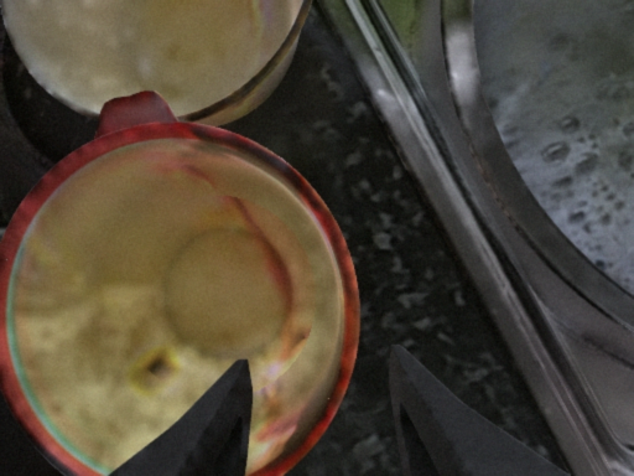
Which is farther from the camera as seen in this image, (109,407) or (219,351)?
(219,351)

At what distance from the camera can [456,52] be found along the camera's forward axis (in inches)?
6.98

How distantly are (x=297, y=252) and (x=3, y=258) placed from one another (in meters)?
0.106

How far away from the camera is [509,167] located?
0.173 meters

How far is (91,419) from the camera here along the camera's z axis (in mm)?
144

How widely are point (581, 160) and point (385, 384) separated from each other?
167 millimetres

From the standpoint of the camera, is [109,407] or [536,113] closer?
[109,407]

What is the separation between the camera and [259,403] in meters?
0.163

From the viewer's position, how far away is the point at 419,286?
0.608 ft

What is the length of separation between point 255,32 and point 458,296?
162 millimetres

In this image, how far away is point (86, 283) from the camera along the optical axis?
165mm

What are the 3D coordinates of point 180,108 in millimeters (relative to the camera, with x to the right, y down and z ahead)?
(-67, -63, 187)

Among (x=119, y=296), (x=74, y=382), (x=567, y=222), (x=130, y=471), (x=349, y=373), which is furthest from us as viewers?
(x=567, y=222)

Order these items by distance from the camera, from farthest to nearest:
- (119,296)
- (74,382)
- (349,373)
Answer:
(119,296) > (74,382) > (349,373)

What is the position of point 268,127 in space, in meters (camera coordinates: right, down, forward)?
(-0.025, -0.056, 0.196)

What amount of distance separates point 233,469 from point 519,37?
0.837 feet

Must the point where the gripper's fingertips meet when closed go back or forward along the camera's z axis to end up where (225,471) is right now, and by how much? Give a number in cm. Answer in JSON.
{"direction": "back", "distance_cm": 1.9}

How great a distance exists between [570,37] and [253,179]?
20.3 cm

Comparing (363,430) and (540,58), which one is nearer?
(363,430)

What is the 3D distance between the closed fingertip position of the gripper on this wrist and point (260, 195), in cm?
8.2

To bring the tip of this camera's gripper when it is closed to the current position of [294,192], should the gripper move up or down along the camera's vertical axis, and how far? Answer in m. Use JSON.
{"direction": "up", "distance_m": 0.052}

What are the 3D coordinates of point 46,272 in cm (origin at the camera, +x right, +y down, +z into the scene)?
(-10.3, 1.3, 14.6)

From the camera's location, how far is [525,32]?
22.2 centimetres

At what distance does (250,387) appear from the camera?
0.110 m

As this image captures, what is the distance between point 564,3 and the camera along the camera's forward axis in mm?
221

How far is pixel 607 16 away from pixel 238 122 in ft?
0.711

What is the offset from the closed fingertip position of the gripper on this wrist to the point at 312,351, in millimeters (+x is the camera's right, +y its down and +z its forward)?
(-3, 10, 51)
